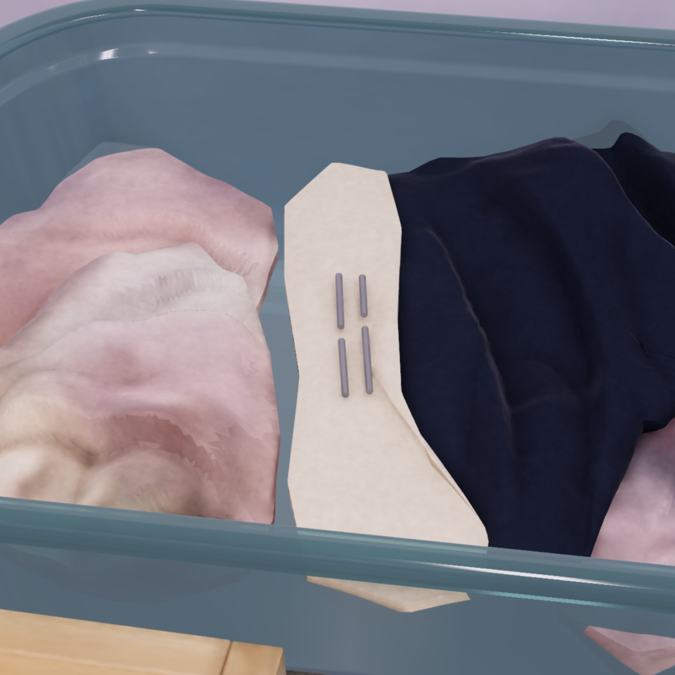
1. Tell me how far into the scene point <576, 481> sits, measured from the camera. (Unit: centimeters) Roughly is fine. Say it as you would aloud.
Seventy centimetres.
2. How far apart are point <549, 193> and point <102, 199> in real space, point to point, in centimeters? Roughly is fine. Say it as you would aloud.
Sixteen centimetres.
3. Can you measure point <454, 365> to point <309, 432>, in centimeters? Roughly is fine. Say it as you would aloud.
Five centimetres.
